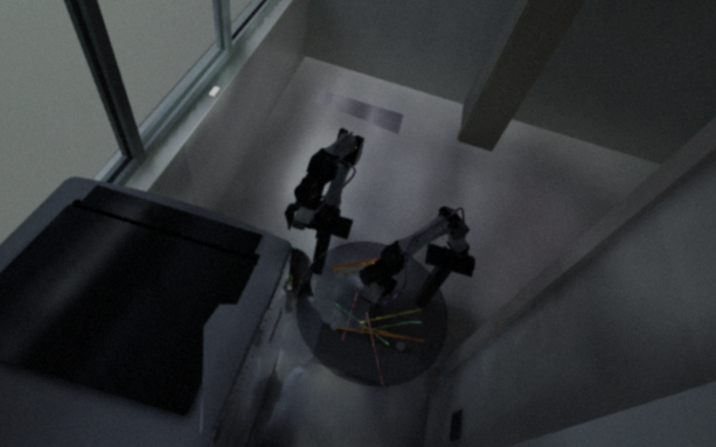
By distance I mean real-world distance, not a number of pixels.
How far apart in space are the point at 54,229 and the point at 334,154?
2.476ft

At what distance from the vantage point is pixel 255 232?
1.038 metres

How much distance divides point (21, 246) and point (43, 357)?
285 millimetres

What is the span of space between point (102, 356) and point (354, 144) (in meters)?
0.958

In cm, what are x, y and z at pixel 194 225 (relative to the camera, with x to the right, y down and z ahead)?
(-40.6, 0.6, 101.4)

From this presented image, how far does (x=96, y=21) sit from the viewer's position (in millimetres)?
1106

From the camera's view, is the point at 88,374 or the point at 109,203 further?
the point at 109,203

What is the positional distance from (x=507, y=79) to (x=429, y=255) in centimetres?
140.3

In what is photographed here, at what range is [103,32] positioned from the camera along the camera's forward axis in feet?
3.749

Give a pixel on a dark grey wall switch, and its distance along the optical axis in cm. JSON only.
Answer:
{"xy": [458, 426], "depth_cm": 141.7}

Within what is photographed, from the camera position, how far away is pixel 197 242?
102.4 centimetres

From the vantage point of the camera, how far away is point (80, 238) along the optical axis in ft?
3.049

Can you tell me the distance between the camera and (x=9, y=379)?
74.0cm

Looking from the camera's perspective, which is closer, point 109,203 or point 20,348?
point 20,348

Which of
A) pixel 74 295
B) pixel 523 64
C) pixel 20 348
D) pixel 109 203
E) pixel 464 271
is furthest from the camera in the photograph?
pixel 523 64

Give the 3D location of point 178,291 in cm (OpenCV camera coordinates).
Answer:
(-39.5, 14.9, 89.7)

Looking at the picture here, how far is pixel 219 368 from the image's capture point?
810mm

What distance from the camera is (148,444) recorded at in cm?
72.3
